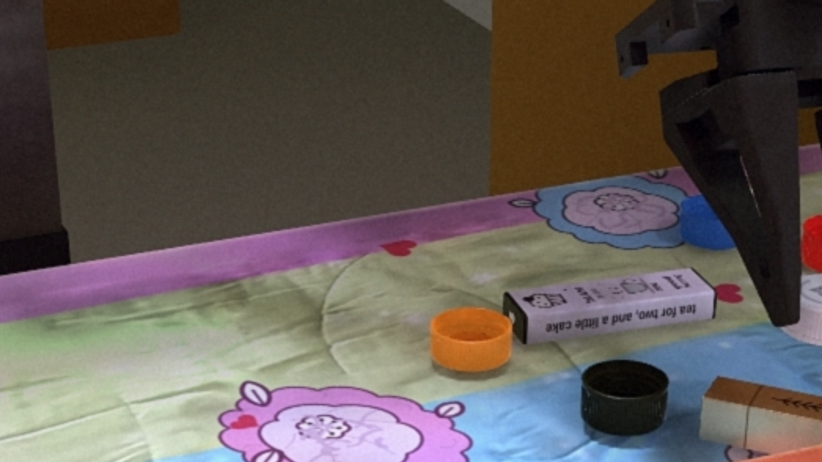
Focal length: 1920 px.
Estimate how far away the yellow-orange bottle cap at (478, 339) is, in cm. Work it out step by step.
Real span ≈ 2.9 cm
Opposite edges: (431, 339), (510, 339)
Span in pixels = 510 - 431 = 79 px
Distance = focal length · real span / span in pixels = 1920 · 2.9 / 79 = 70.5 cm
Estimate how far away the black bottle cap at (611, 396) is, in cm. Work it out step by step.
Real span ≈ 3.0 cm
Opposite edges: (581, 395), (667, 400)
Span in pixels = √((667 - 581)² + (400 - 395)²) = 86 px
Distance = focal length · real span / span in pixels = 1920 · 3.0 / 86 = 67.0 cm
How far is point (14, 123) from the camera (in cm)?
100.6
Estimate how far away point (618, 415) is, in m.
0.660
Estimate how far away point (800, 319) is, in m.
0.594
